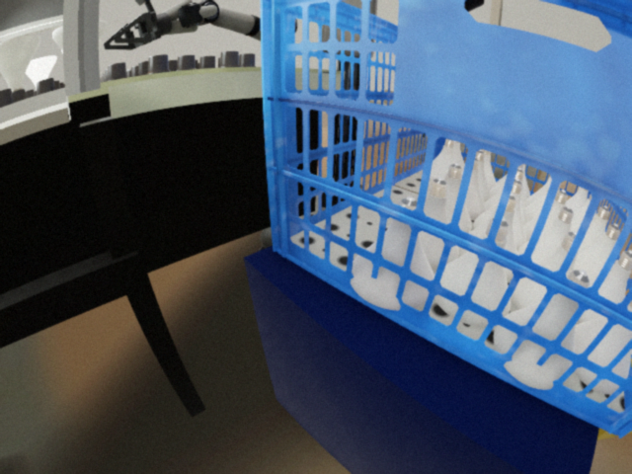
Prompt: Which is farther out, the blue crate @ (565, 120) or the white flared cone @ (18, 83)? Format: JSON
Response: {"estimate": "white flared cone"}

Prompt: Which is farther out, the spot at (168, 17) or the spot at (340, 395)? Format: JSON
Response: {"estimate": "spot at (168, 17)"}

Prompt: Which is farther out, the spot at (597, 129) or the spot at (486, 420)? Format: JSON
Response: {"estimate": "spot at (486, 420)"}

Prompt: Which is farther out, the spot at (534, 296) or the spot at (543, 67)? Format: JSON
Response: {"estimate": "spot at (534, 296)"}

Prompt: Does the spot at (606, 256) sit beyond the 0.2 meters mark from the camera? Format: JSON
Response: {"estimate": true}

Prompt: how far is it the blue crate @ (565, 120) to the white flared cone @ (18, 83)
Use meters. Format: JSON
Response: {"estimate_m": 0.795}

